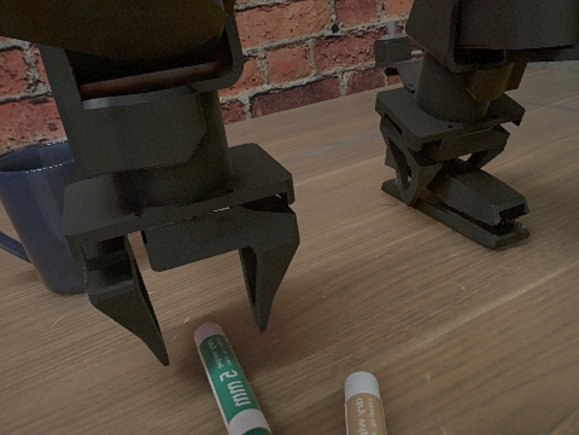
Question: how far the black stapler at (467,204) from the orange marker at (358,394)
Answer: 20.1 cm

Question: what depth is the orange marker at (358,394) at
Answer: 23.3 cm

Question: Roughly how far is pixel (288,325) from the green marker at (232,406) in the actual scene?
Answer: 8.6 cm

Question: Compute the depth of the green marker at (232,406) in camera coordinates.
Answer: 23.8 cm

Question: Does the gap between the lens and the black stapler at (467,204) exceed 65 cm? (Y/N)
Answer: N

